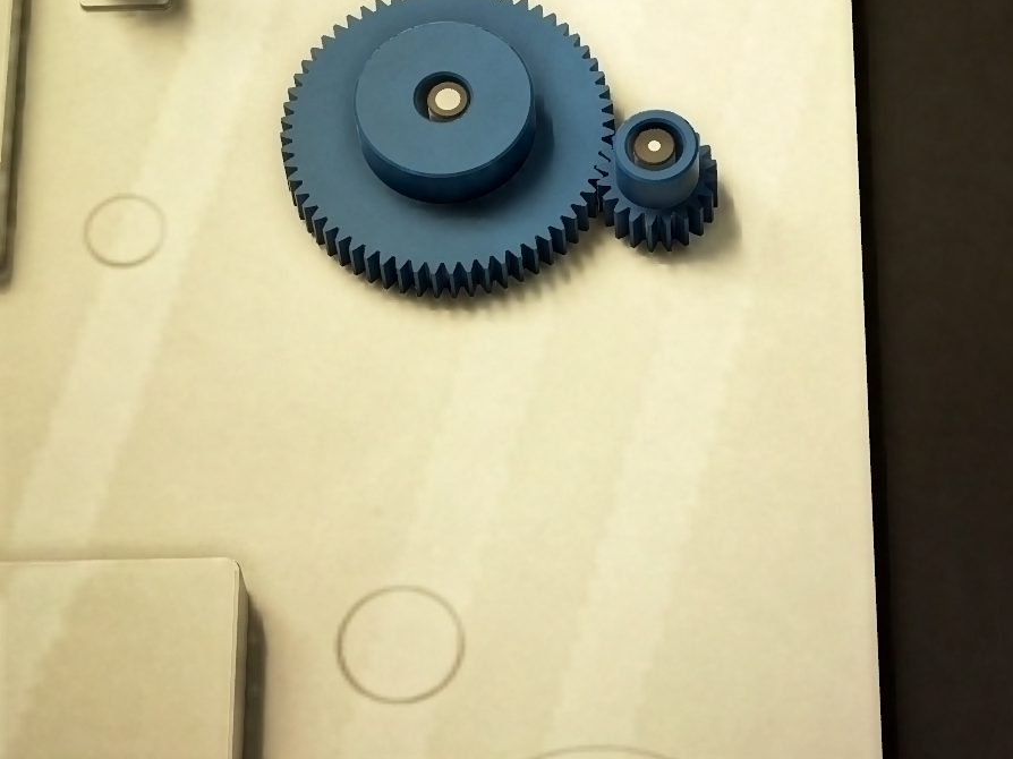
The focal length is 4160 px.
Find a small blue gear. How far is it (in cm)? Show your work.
Position in the image: (678, 188)
Edges: (597, 183), (717, 177)
Span in the image = sqrt((717 - 597)^2 + (183 - 177)^2) = 120 px
Actual span ≈ 2.2 cm
Depth = focal length * actual span / span in the image = 4160 * 2.2 / 120 = 76.3 cm
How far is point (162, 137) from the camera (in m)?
0.79
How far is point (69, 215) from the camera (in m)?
0.78
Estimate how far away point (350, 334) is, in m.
0.77
